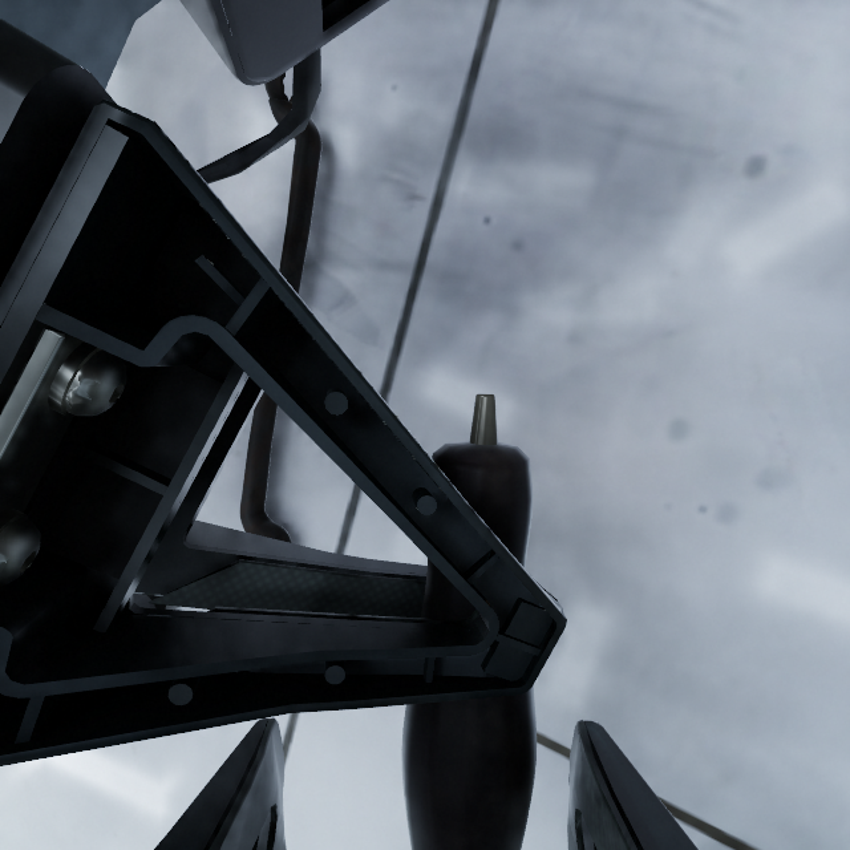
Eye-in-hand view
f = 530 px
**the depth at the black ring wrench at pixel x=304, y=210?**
0.220m

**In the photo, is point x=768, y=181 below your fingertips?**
no

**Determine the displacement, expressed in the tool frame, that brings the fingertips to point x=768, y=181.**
right by 0.113m, up by 0.093m, forward by 0.129m

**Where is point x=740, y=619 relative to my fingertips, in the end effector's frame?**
right by 0.113m, down by 0.049m, forward by 0.083m

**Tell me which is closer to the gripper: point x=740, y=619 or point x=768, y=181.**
point x=740, y=619

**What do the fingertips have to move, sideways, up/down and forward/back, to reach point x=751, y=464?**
right by 0.113m, up by 0.004m, forward by 0.100m

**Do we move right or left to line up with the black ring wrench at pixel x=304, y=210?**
left

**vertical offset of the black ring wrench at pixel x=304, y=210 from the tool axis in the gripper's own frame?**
up by 0.083m

